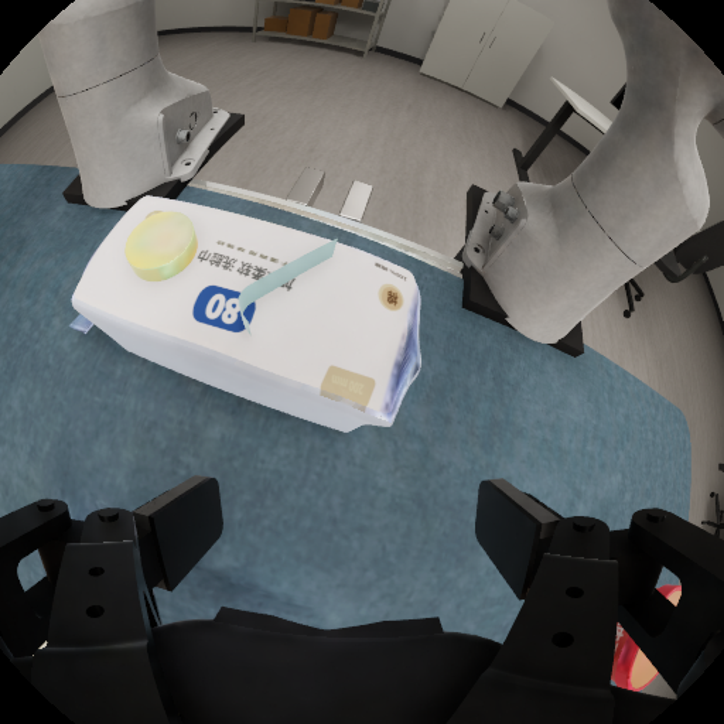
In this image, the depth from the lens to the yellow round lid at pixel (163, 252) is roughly fourteen centimetres.
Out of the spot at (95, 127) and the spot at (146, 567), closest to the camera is the spot at (146, 567).
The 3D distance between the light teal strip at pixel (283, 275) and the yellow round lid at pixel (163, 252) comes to seven centimetres.
